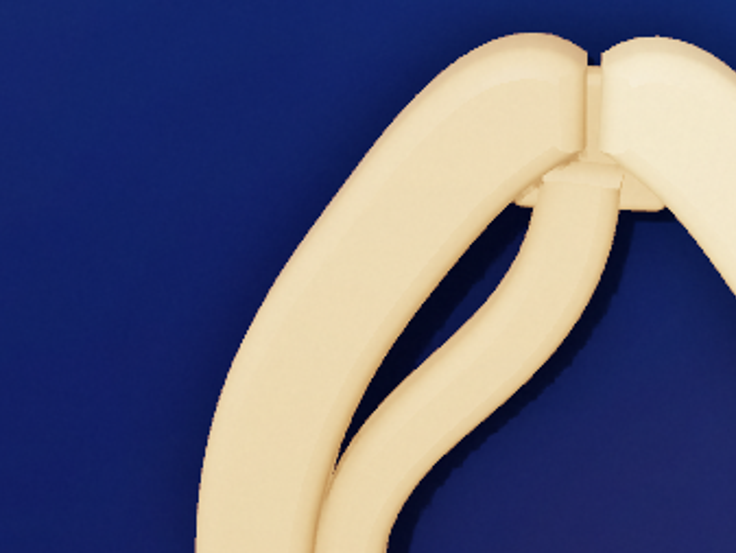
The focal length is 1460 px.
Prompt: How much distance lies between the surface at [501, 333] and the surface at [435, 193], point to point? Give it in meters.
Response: 0.014 m

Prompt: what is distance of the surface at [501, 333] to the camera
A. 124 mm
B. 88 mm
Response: A.

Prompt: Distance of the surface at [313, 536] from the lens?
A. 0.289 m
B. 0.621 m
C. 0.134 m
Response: C.

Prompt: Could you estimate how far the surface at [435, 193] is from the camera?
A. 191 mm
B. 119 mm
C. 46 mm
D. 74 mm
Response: B.

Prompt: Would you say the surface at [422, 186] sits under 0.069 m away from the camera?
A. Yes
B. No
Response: B.

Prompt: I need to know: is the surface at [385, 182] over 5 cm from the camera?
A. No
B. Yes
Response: B.

